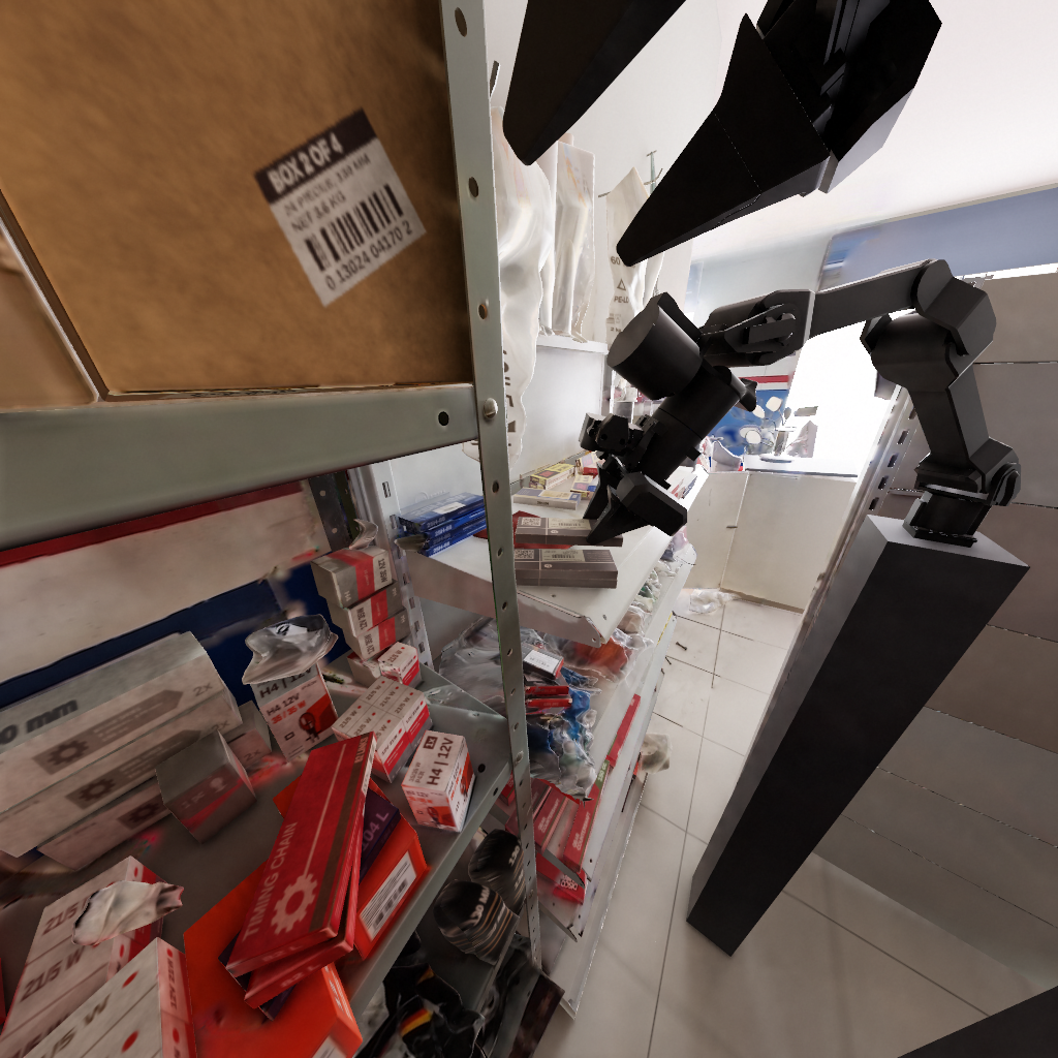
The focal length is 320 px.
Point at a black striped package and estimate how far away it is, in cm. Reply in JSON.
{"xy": [474, 908], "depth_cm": 44.6}
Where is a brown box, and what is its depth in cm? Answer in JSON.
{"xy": [564, 533], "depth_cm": 37.7}
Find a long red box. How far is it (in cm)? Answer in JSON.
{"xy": [310, 901], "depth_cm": 20.7}
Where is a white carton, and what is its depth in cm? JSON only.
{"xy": [115, 772], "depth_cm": 30.6}
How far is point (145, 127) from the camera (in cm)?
10.9
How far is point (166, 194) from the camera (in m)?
0.115
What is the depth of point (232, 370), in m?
0.138
